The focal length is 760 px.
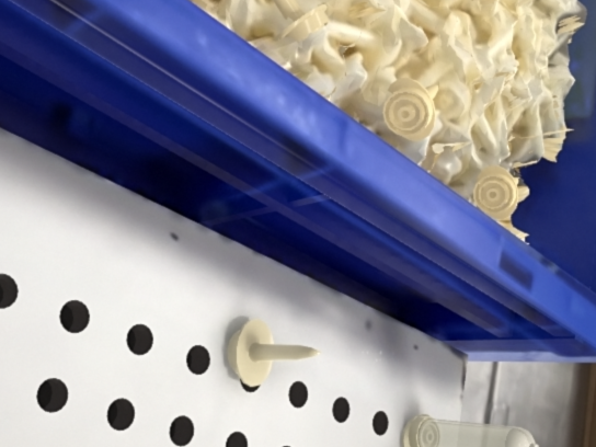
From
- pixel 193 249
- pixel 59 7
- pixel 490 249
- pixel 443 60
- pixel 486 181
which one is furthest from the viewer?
pixel 486 181

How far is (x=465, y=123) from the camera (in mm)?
324

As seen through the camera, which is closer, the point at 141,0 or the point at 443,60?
the point at 141,0

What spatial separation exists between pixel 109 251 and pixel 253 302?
62mm

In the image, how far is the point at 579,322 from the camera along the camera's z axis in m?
0.326

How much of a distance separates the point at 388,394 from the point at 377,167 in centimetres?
11.6

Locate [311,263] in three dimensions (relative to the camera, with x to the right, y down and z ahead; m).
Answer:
(0.006, 0.019, 0.357)

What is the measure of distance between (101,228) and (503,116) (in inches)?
7.92

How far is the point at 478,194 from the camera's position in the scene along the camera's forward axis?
339 mm

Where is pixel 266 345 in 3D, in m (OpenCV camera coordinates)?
(-0.011, 0.042, 0.257)

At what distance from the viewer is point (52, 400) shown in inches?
8.87

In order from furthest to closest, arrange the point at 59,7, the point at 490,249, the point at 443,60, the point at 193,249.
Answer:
1. the point at 443,60
2. the point at 490,249
3. the point at 193,249
4. the point at 59,7

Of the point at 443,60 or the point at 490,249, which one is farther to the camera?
the point at 443,60

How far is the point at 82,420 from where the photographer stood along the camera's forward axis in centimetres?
22.1

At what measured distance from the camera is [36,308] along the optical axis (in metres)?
0.216

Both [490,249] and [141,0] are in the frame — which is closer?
[141,0]

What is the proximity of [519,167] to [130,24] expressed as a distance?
254 mm

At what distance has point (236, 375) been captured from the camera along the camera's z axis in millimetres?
264

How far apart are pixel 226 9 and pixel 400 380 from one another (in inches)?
6.77

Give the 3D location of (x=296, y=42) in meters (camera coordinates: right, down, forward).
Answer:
(-0.001, -0.057, 0.247)

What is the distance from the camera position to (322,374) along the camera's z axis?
294 mm

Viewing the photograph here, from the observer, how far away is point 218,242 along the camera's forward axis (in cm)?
26.7

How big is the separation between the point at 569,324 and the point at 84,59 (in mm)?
220
